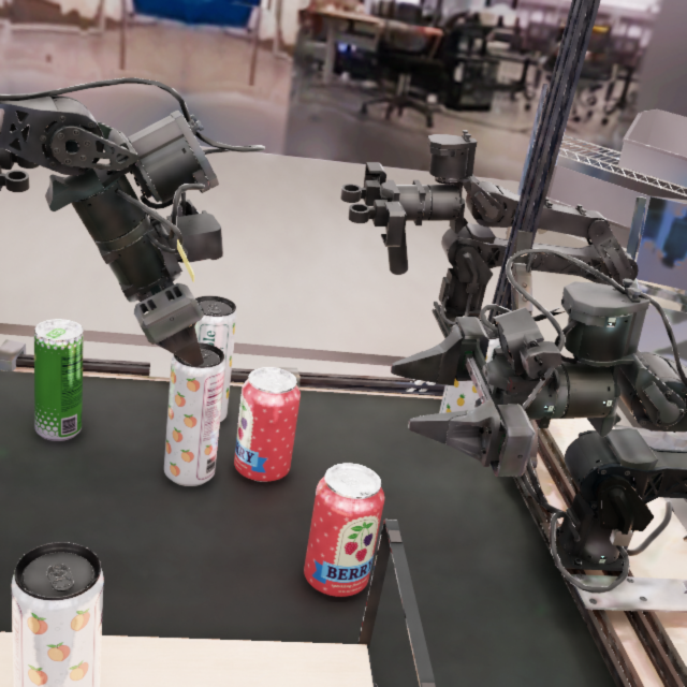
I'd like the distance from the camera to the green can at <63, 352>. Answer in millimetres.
1011
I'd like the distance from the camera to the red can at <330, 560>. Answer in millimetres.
872
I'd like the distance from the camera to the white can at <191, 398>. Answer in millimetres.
968
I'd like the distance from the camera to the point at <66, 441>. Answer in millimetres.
1068
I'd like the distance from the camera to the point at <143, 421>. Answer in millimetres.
1130
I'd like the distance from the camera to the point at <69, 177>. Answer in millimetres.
837
